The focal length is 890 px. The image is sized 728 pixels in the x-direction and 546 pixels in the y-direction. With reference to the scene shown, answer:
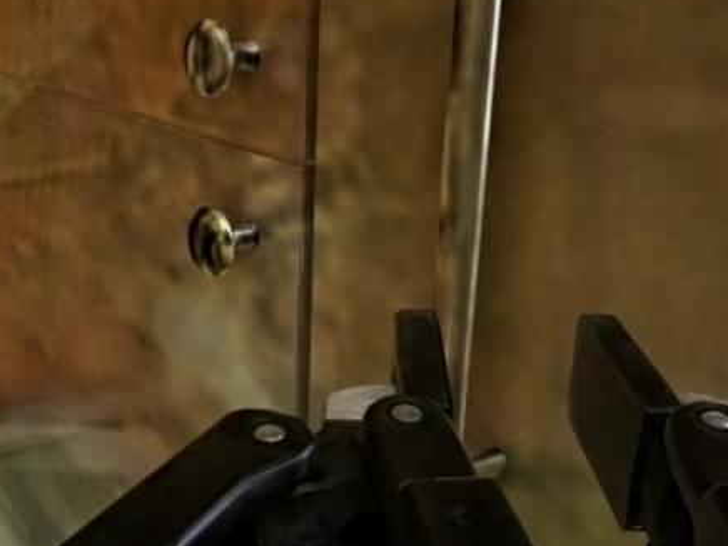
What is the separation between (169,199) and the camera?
0.450m

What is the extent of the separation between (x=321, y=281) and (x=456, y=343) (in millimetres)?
109

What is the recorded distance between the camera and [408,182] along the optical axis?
0.302 metres

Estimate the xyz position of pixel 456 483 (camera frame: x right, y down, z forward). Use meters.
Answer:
(0.010, 0.023, 0.097)

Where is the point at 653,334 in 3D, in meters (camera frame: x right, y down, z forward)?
(0.076, 0.016, 0.235)

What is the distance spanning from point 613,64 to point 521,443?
0.388 ft

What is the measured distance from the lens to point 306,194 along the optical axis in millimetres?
358

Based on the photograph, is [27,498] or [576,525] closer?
[576,525]

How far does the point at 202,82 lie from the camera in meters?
0.350

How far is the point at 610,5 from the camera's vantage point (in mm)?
230

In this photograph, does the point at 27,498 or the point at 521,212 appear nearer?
the point at 521,212

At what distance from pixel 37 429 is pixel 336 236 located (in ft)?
1.528

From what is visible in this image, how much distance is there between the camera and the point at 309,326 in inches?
14.85

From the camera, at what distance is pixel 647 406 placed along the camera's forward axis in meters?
0.131

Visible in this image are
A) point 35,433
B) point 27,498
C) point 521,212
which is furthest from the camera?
point 27,498

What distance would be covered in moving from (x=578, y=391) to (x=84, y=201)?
0.442m

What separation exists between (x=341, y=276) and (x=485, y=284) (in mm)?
77

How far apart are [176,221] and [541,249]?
0.239m

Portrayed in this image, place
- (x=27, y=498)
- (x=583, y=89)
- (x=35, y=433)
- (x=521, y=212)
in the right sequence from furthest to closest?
(x=27, y=498) > (x=35, y=433) > (x=521, y=212) > (x=583, y=89)

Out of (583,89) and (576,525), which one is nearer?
(583,89)

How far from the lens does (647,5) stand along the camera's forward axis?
22.2 centimetres

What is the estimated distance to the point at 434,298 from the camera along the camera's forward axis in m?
0.254

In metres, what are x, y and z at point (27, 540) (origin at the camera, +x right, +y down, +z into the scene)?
(-0.302, 0.240, 0.785)
